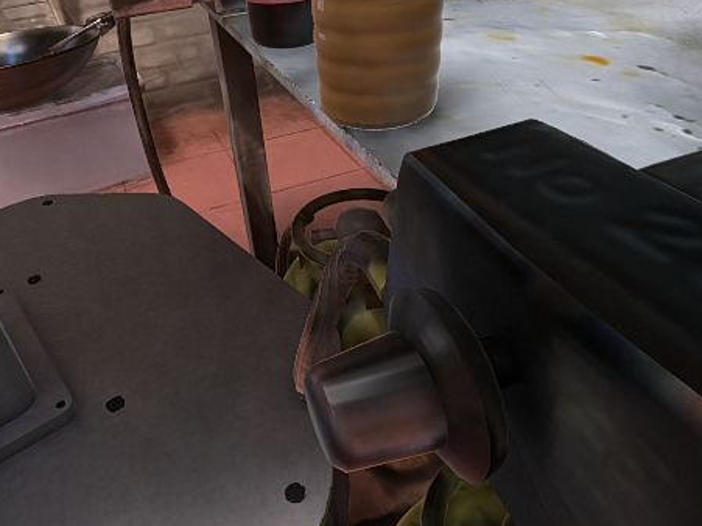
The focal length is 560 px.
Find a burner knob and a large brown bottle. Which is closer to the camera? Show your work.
Burner knob: pixel (379, 408), depth ≈ 9.6 cm
Large brown bottle: pixel (377, 58), depth ≈ 30.5 cm
Compare the depths: 9.6 < 30.5
Closer to the camera: burner knob
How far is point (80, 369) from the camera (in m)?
0.418
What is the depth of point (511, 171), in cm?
12.2
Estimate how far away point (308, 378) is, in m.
0.103
